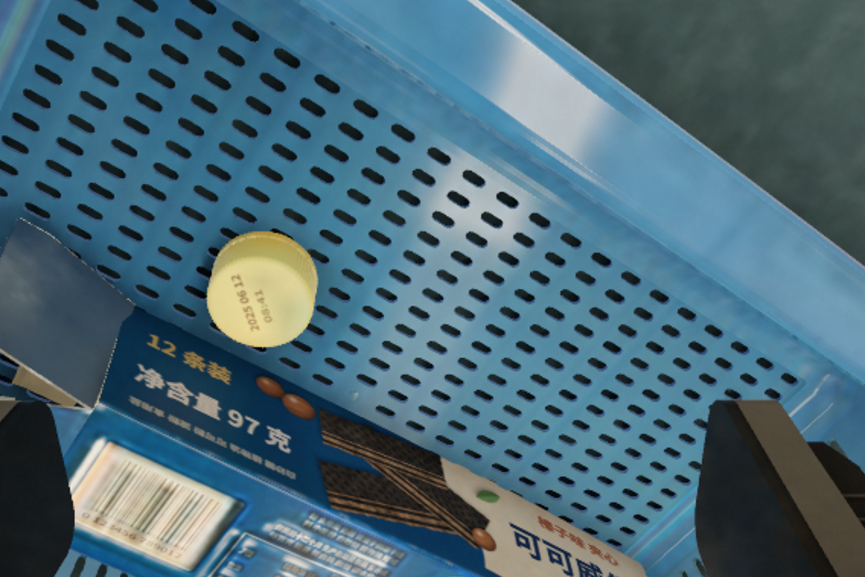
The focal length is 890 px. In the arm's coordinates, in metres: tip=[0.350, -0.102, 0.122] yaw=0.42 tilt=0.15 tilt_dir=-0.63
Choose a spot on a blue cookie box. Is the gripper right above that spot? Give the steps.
Blue cookie box: pixel (383, 519)
Spot straight below the gripper: (379, 92)
Offset right in the image ~ -0.004 m
Offset up in the image ~ -0.113 m
Image right, in the arm's axes = (cos(yaw), sin(yaw)) = (cos(0.42), sin(0.42)) = (0.913, 0.408)
Image up, in the arm's axes = (-sin(yaw), cos(yaw)) = (-0.408, 0.913)
Move = offset right * image right + offset up * image up = -0.004 * (0.913, 0.408) + (-0.113) * (-0.408, 0.913) = (0.042, -0.105) m
Target = tip + move = (0.350, -0.102) + (0.042, -0.105) = (0.392, -0.207) m
Length of the move = sqrt(0.042**2 + (-0.105)**2) = 0.113 m
Lined up (within 0.02 m)? 0.113 >= 0.02, so no
